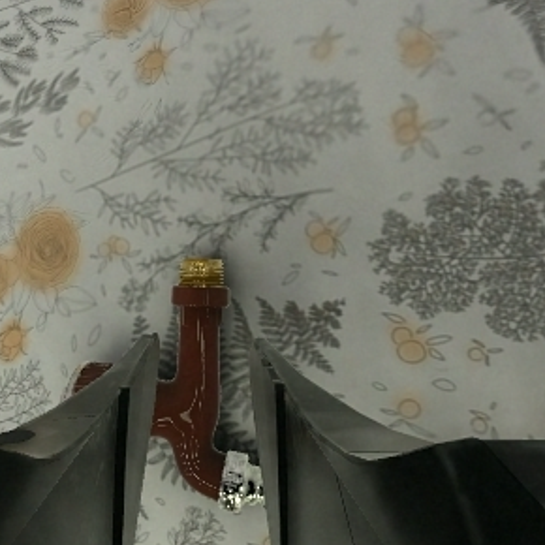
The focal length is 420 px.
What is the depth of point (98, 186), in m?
0.233
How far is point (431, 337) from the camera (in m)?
0.179
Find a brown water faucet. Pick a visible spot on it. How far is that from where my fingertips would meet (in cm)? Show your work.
Where the fingertips would meet: at (204, 336), depth ≈ 13.8 cm
Brown water faucet: at (198, 410), depth ≈ 18.2 cm
Ahead = object depth − fingertip depth = 18.2 − 13.8 = 4.4 cm
Right of the fingertips ≈ -0.4 cm
Down from the fingertips ≈ 4.2 cm
Total distance = √(ahead² + right² + down²) = √(4.4² + (-0.4)² + 4.2²) = 6.1 cm
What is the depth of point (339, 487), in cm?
6.4
